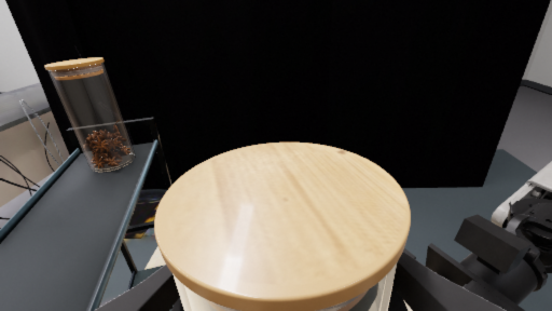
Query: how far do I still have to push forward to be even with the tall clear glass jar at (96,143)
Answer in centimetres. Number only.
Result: 27.3
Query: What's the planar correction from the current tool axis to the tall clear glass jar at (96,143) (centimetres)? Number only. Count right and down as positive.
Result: [-26.6, 6.6]
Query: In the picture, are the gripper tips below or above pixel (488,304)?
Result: above
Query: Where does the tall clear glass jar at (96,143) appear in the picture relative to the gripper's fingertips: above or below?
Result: above
